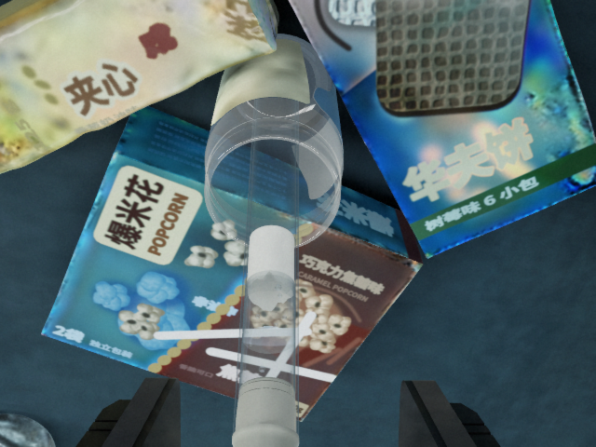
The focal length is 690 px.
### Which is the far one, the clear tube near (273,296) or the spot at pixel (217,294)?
The spot at pixel (217,294).

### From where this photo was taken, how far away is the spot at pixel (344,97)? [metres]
About 0.308 metres.

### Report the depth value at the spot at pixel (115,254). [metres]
About 0.354 metres.

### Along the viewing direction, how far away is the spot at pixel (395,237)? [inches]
About 14.5 inches.

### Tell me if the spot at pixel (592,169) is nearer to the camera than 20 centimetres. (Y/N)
N.

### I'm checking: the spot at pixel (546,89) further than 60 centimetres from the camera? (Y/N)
N.

